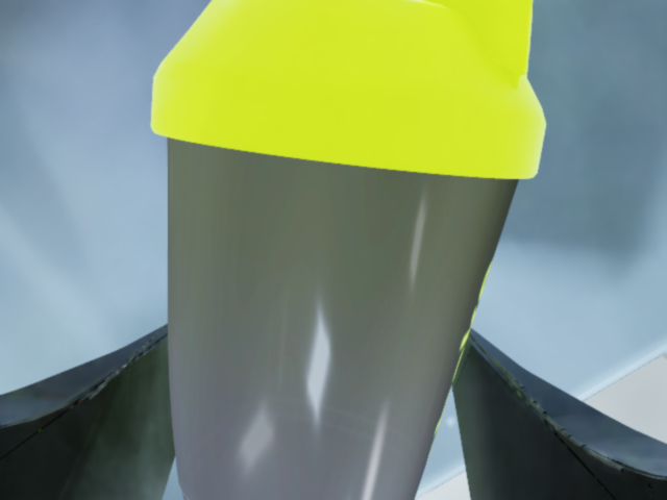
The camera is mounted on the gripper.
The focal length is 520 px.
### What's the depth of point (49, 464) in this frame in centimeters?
7.8cm

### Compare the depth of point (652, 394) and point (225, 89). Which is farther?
point (652, 394)

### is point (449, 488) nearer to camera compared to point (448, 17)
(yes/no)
no

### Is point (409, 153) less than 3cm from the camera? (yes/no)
no

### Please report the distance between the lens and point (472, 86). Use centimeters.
8.6cm

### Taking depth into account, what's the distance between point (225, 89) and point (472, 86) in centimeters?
4.0cm

